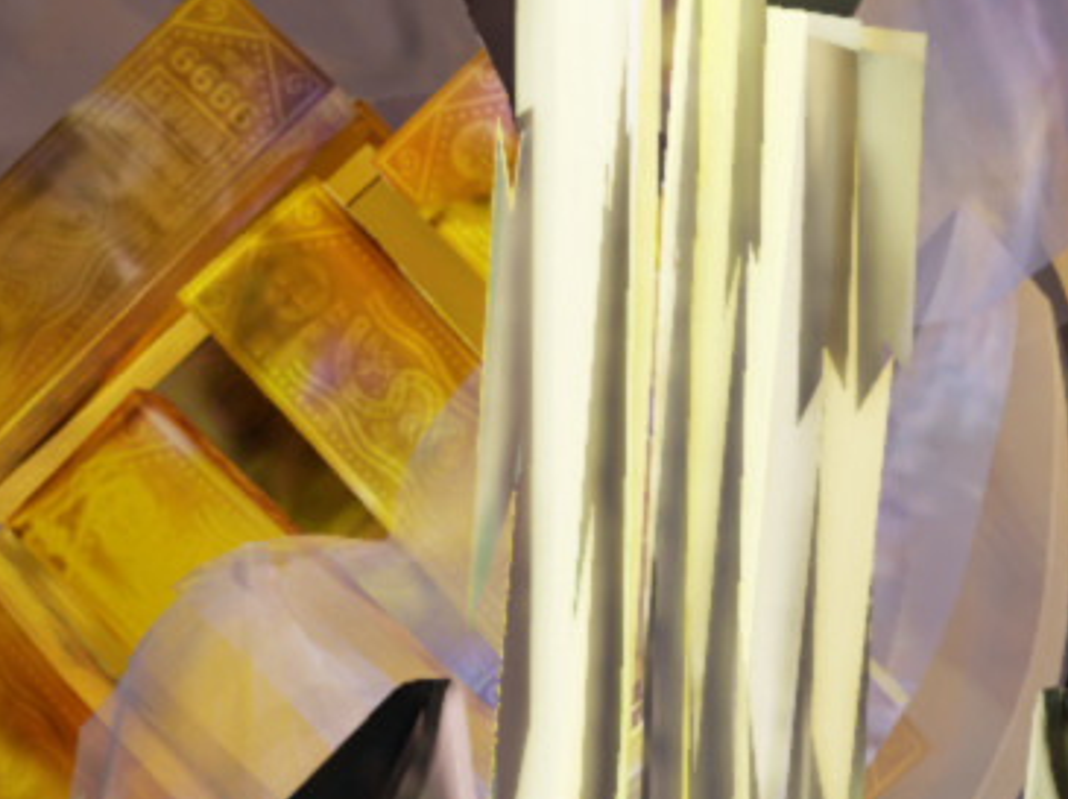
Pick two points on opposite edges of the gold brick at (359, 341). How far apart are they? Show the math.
True size ≈ 6.1 cm
Endpoints: (282, 412), (421, 287)
Apparent size = √((421 − 282)² + (412 − 287)²) = 187 px
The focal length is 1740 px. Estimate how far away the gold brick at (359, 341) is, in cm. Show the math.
Distance from the camera = focal length × true size ÷ apparent size = 1740 × 6.1 ÷ 187 = 56.8 cm
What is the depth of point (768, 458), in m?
0.095
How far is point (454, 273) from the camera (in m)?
0.623
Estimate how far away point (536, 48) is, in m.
0.088
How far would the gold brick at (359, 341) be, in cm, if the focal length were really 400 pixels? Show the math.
Distance from the camera = focal length × true size ÷ apparent size = 400 × 6.1 ÷ 187 = 13.0 cm
